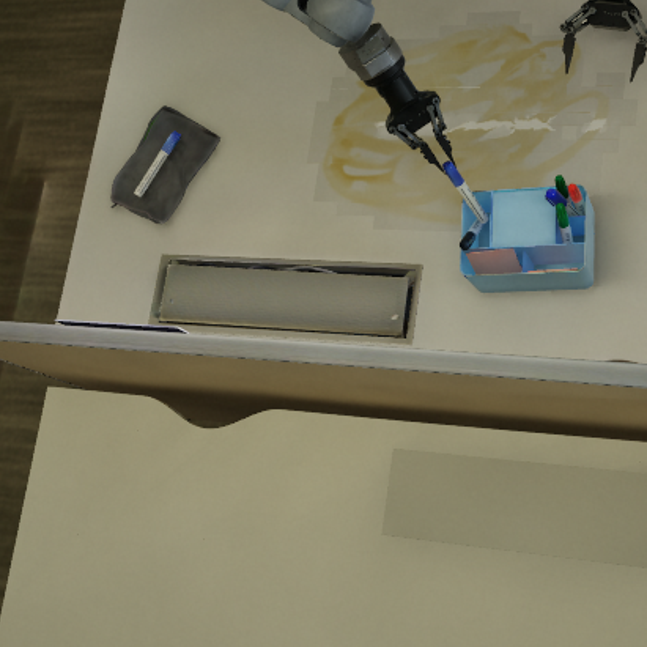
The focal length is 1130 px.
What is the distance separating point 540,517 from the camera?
1741 mm

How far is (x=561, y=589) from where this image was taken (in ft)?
5.592

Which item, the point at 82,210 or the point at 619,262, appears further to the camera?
the point at 82,210

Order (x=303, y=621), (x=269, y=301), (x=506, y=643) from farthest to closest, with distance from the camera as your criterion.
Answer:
(x=269, y=301) > (x=303, y=621) > (x=506, y=643)

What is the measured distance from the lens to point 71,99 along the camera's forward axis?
3292 millimetres

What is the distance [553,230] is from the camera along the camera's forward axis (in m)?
1.741

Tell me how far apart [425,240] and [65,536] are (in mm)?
823

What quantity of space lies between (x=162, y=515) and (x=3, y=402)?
128.7 centimetres

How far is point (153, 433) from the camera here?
202.8 centimetres

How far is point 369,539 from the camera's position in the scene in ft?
6.021

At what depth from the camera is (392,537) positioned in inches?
71.71

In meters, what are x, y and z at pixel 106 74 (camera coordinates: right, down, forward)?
(-0.616, -0.708, 3.268)

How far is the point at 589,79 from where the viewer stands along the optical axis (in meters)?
1.879

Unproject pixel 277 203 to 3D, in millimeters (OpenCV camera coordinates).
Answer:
(-81, -214, 2039)

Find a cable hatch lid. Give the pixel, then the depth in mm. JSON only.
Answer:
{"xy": [298, 299], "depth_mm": 1973}

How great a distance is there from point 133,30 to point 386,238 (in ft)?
2.355

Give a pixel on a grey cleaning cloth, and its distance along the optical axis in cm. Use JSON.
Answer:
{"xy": [186, 158], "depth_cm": 212.6}

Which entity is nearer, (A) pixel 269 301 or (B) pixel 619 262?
(B) pixel 619 262

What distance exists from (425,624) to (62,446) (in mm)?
751
